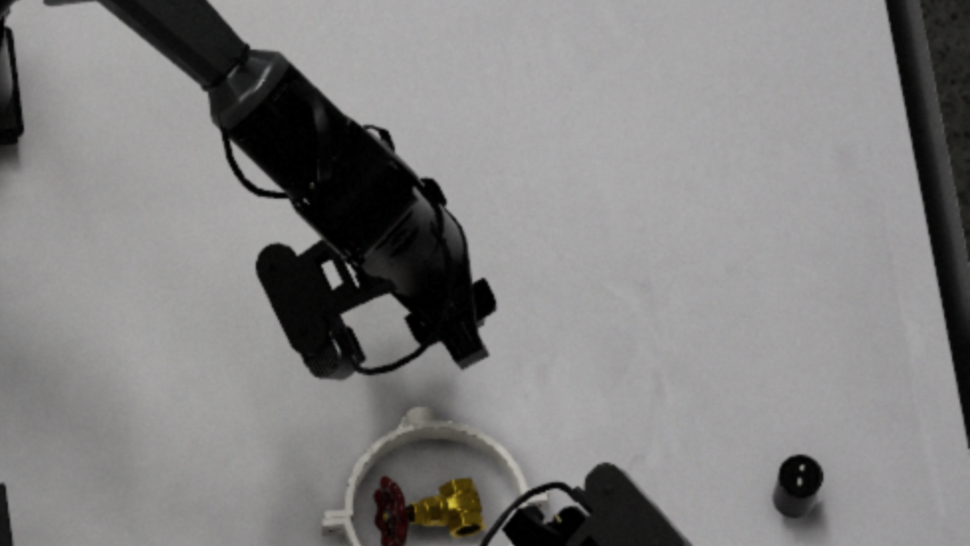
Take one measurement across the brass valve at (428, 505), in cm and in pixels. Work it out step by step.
True span ~ 6.9 cm
Endpoints: (375, 520), (477, 493)
Span in the image = sqrt((477 - 375)**2 + (520 - 493)**2) = 106 px
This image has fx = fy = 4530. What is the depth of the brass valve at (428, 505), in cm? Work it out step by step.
Depth = focal length * true span / span in the image = 4530 * 6.9 / 106 = 294.9 cm
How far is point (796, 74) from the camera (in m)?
3.056
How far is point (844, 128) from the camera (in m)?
3.042
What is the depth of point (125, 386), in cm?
298.3
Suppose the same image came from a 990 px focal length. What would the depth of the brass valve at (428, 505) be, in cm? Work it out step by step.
Depth = focal length * true span / span in the image = 990 * 6.9 / 106 = 64.4 cm
